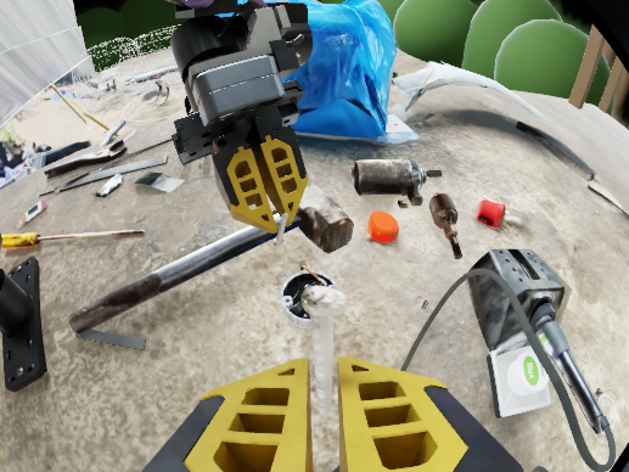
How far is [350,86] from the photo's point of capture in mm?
383

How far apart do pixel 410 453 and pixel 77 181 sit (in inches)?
24.78

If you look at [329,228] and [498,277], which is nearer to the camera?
[498,277]

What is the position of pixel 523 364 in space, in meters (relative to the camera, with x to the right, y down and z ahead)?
(0.200, 0.121, 0.205)

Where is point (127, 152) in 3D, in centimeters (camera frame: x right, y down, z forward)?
(-38.1, -17.1, 48.5)

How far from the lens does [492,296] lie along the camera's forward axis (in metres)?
0.25

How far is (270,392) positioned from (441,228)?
343 mm

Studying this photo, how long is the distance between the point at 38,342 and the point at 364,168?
0.47 meters

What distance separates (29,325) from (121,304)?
151 mm

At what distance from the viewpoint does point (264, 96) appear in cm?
12.5

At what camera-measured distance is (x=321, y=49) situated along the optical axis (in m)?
0.36

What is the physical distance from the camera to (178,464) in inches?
1.31

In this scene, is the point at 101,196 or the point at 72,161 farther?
the point at 72,161

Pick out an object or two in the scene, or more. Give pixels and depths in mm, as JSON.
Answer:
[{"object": "sledgehammer", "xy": [146, 286], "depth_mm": 258}, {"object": "motor armature", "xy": [442, 212], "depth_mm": 343}, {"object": "screwdriver", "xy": [34, 236], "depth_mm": 304}, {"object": "locking pliers", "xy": [91, 157], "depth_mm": 457}, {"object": "dark grey cable", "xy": [533, 340], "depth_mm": 122}]

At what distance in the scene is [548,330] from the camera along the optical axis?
0.604 feet

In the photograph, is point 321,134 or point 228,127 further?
point 321,134

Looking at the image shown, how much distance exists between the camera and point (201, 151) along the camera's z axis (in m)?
0.20

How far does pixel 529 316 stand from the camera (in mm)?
203
